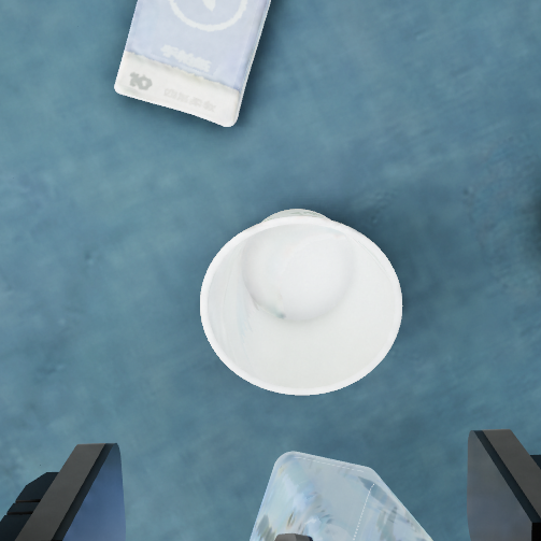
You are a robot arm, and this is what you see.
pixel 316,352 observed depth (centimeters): 34.4
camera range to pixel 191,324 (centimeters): 39.2
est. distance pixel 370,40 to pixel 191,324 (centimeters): 15.7
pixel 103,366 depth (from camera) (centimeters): 39.6
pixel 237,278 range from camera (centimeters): 36.8
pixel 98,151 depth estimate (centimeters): 37.8
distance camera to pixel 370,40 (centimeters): 36.6
